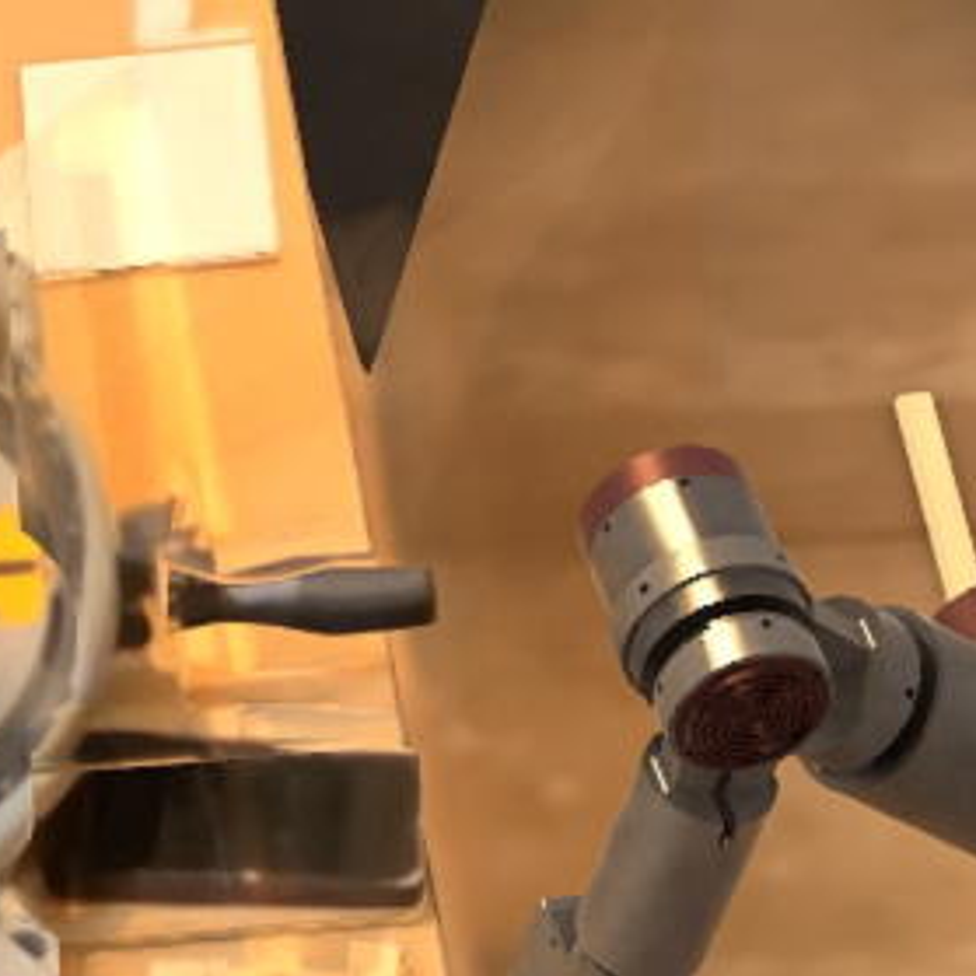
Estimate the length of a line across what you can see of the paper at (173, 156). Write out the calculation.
Actual size ≈ 11.8 cm
Endpoints: (28, 171), (265, 148)
Apparent size = √((265 − 28)² + (171 − 148)²) = 238 px
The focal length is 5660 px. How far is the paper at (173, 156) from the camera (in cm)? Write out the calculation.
Depth = focal length × actual size ÷ apparent size = 5660 × 11.8 ÷ 238 = 280.6 cm
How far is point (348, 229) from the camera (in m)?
2.969
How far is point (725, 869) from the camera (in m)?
2.039
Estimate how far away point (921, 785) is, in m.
2.076
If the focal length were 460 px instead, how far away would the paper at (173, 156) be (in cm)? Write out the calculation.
Depth = focal length × actual size ÷ apparent size = 460 × 11.8 ÷ 238 = 22.8 cm
